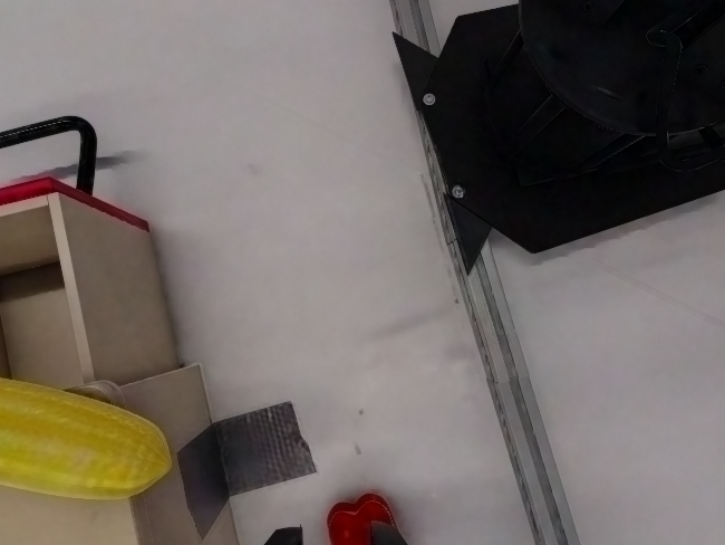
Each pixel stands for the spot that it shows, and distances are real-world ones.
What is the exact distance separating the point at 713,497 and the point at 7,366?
0.48m

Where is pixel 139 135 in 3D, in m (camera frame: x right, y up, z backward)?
(-0.159, 0.097, -0.265)

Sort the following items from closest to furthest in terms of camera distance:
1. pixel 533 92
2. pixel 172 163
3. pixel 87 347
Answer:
pixel 87 347
pixel 533 92
pixel 172 163

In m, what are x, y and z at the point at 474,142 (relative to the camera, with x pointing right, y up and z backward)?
(0.072, 0.083, -0.251)

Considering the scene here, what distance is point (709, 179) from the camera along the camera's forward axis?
257 mm

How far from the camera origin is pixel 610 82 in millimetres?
169

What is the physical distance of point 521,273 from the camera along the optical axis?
0.27 meters

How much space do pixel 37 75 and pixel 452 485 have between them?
0.41 m

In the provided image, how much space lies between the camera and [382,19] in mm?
286

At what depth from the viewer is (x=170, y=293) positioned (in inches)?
9.94

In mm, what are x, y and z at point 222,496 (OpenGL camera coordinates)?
(-89, -142, -227)

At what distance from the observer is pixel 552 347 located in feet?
0.86

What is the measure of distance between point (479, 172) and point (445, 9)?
13.6cm

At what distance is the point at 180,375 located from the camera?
0.21m

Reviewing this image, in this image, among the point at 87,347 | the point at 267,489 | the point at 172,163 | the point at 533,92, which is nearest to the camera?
the point at 87,347

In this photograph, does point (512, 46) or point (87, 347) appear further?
point (512, 46)

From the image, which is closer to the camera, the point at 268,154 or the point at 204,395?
the point at 204,395

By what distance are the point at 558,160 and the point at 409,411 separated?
0.592 ft

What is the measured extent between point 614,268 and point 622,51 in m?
0.15

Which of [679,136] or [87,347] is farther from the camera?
[679,136]

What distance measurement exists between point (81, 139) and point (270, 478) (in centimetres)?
24.2

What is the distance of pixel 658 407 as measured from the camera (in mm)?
263

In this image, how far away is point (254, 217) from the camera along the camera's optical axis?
262mm
